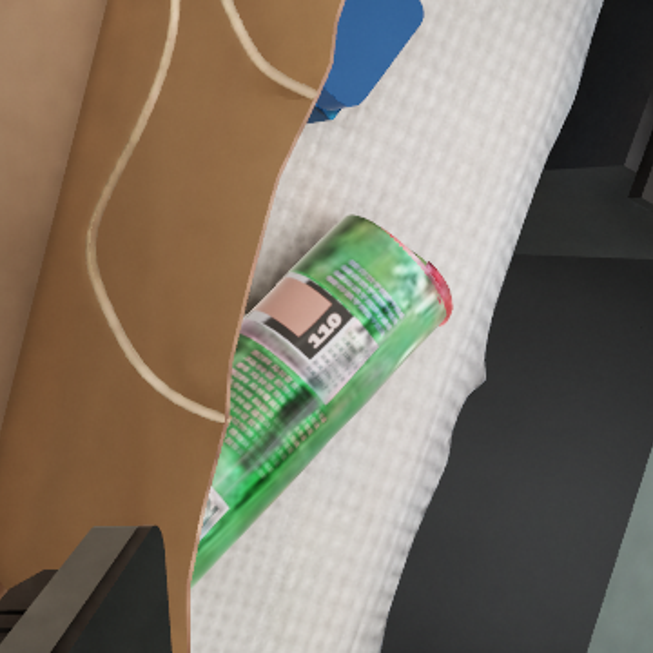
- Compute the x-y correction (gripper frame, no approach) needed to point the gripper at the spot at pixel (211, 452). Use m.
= left: 0.067 and down: 0.041
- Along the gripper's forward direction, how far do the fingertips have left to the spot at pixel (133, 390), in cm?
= 25.6
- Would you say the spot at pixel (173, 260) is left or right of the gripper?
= left
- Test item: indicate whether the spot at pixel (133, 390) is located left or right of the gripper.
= left
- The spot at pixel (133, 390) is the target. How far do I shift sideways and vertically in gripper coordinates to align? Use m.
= left: 0.106 and down: 0.046
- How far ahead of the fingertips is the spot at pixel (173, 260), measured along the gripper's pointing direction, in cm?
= 25.9
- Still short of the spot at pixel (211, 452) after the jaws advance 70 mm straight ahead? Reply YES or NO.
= YES
